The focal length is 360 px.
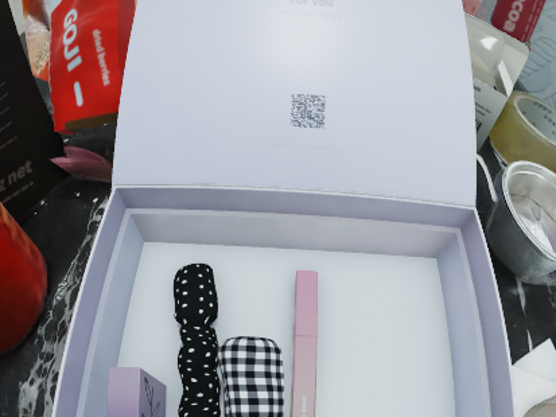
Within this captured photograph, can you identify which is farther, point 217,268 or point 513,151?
point 513,151

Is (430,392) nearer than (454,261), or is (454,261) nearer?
(430,392)

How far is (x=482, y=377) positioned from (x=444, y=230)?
0.315 ft

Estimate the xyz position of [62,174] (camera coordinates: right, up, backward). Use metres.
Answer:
(-0.183, 0.036, -0.270)

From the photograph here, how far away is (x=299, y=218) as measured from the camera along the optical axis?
21.7 cm

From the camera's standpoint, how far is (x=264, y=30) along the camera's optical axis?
0.207m

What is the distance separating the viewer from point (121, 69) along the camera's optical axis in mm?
231

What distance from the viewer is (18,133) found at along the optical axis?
21.5 centimetres

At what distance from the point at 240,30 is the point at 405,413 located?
0.829ft

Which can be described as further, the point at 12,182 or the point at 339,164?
the point at 12,182

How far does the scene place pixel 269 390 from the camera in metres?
0.129

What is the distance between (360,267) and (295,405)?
0.104 meters

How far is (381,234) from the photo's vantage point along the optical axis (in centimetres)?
22.4

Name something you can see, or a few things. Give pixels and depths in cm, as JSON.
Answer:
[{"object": "black white gingham hair clip", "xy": [263, 410], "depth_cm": 12.2}, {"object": "small silver cup", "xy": [524, 240], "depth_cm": 20.9}]

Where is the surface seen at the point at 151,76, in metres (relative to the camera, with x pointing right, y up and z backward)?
(-0.077, 0.085, -0.205)

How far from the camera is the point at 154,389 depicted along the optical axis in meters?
0.158

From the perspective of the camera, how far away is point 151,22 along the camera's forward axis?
206mm

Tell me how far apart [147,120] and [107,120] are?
55mm
